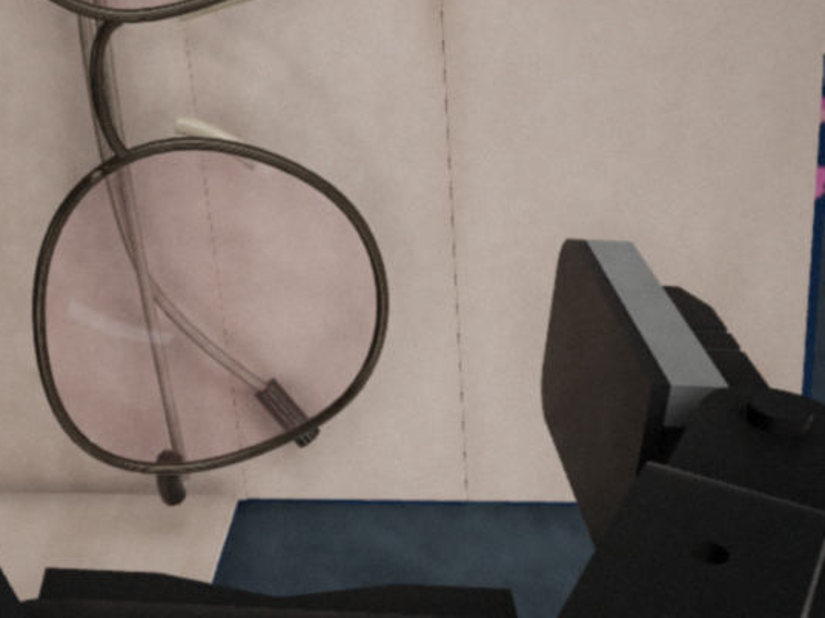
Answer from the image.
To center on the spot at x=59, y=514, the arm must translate left.
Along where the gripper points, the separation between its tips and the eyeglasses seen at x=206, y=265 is 36 mm.
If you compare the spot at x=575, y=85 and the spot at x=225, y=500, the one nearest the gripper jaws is the spot at x=575, y=85.
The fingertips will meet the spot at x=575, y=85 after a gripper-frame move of 43 mm right, 12 mm up and 49 mm forward.
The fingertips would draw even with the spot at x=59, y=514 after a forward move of 60 mm.
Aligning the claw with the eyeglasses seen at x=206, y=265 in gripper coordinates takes 9 mm left and 10 mm down.
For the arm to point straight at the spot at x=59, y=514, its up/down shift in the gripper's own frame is 67 mm down.
